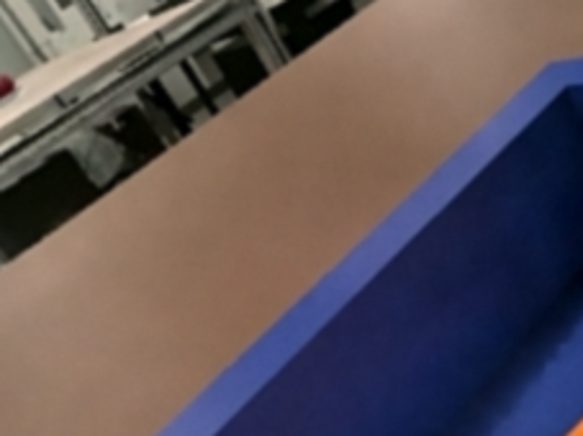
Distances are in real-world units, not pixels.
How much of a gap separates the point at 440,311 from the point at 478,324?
0.064 feet

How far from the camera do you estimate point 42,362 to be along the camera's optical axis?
1.607 feet

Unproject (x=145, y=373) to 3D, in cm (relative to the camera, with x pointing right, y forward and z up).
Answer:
(-7.9, 39.7, -8.6)

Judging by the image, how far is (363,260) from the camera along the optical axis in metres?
0.225

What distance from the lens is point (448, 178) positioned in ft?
0.794

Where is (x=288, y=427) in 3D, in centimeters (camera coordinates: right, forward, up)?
(0.0, 20.0, -5.9)

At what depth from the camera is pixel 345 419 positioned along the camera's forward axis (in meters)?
0.210

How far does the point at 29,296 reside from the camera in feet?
2.096

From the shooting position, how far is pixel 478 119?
45.1 centimetres

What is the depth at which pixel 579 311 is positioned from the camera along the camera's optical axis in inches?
9.69

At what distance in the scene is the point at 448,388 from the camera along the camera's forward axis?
232mm

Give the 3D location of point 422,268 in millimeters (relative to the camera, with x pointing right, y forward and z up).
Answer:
(42, 223, -16)

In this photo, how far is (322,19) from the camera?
1822mm
